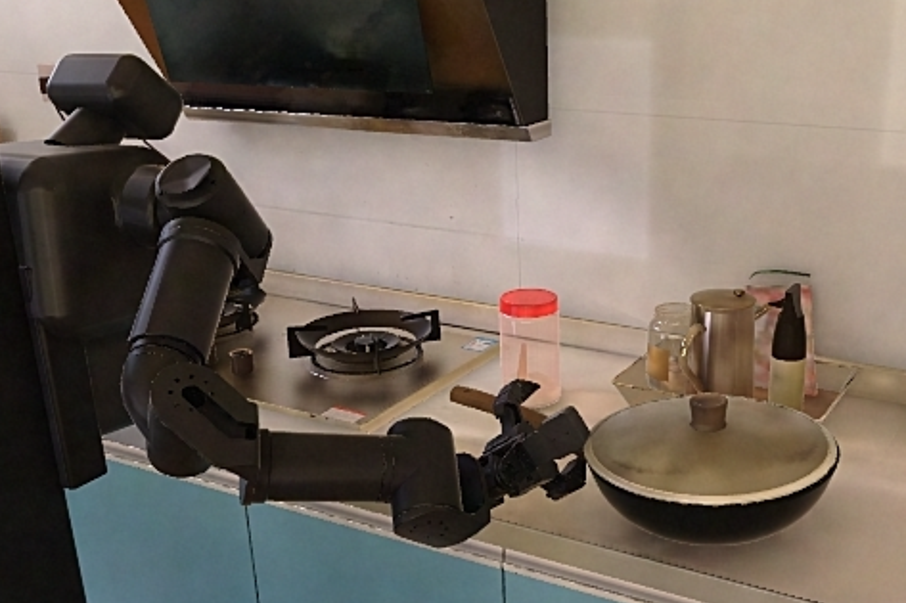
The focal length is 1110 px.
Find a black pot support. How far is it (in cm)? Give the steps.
Location: (334, 322)
Edges: (287, 335), (440, 335)
Span in the image = 440 - 287 = 153 px
Physical span ≈ 27.6 cm
Depth = focal length * physical span / span in the image = 1110 * 27.6 / 153 = 200.2 cm
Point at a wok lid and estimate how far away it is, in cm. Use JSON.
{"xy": [646, 446], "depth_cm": 139.9}
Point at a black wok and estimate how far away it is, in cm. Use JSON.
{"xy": [730, 533], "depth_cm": 132.4}
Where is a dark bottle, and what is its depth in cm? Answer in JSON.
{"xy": [788, 372], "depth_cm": 169.8}
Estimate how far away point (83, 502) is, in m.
1.977
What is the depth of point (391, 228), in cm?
223.6
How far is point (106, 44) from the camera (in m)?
2.438
